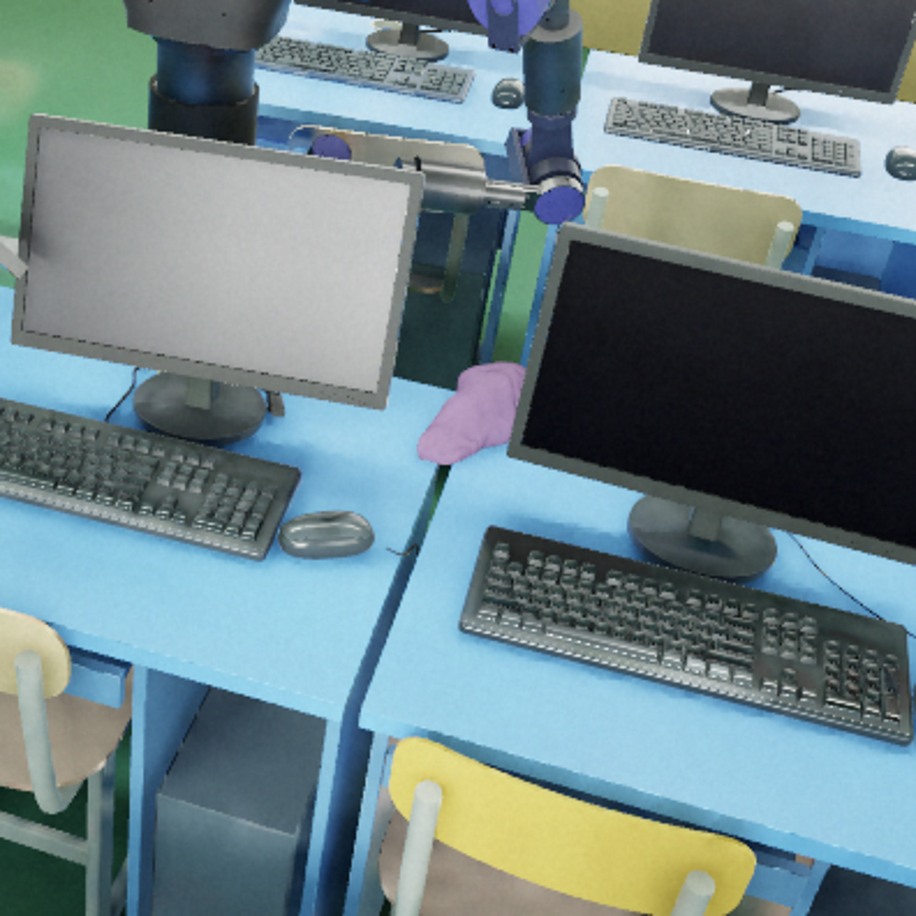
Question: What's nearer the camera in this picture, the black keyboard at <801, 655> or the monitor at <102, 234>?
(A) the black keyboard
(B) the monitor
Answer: (A)

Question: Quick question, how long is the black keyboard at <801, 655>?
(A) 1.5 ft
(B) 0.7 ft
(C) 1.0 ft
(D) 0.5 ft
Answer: (A)

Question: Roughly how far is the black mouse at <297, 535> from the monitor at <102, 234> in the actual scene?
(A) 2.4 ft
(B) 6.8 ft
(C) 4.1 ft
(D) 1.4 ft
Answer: (D)

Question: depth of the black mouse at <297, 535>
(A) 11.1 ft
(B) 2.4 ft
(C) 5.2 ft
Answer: (C)

